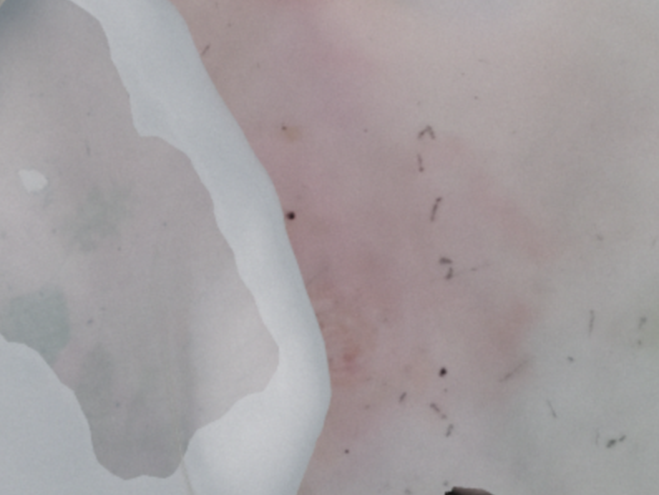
Distance of the point at (370, 323) from the lens? 30.4 centimetres
What's the length of the vector from the point at (385, 442) to the point at (629, 153)? 15.4 centimetres
Looking at this photo, what's the depth of the point at (656, 347)? 33.7 centimetres
Let me know the depth of the point at (322, 492). 30.5 centimetres
what's the real distance the point at (656, 347) to the point at (322, 492) 15.5 centimetres
Can you tell how far the point at (385, 442) is from the camera? 31.1 centimetres
what is distance of the point at (629, 153) to the camera 32.6 centimetres
What depth does the camera see the point at (384, 40) at? 29.6 centimetres
